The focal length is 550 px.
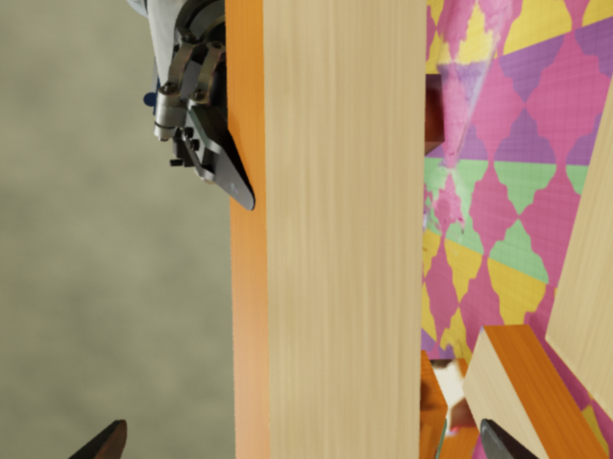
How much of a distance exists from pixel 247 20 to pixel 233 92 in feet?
0.098

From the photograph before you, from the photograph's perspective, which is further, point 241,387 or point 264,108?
point 241,387

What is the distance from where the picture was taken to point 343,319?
23.0 centimetres

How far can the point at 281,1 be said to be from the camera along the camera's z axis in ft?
0.664

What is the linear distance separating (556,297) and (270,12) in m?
0.243

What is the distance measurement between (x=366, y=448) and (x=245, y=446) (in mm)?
53

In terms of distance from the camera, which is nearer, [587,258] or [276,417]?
[276,417]

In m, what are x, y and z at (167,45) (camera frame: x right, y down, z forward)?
(-0.086, -0.113, 0.340)

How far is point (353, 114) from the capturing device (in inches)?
8.75

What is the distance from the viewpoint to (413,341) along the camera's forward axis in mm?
249

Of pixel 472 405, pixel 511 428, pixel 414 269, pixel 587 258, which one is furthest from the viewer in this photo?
pixel 472 405

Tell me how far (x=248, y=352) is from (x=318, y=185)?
0.077 metres

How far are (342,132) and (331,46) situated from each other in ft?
0.108

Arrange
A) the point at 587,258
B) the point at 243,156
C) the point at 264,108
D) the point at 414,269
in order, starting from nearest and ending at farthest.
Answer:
the point at 264,108, the point at 243,156, the point at 414,269, the point at 587,258

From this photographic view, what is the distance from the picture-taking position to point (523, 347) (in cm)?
42.3

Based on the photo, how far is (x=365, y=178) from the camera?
228 millimetres

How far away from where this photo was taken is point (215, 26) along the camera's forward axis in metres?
0.305

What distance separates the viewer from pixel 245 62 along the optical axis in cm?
21.7

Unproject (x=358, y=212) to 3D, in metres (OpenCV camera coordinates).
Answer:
(0.022, -0.007, 0.228)

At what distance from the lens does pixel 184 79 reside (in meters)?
0.282

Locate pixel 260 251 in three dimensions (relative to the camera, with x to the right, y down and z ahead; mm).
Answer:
(-18, 8, 215)

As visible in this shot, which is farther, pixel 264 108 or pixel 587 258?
pixel 587 258

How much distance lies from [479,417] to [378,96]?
32.2cm
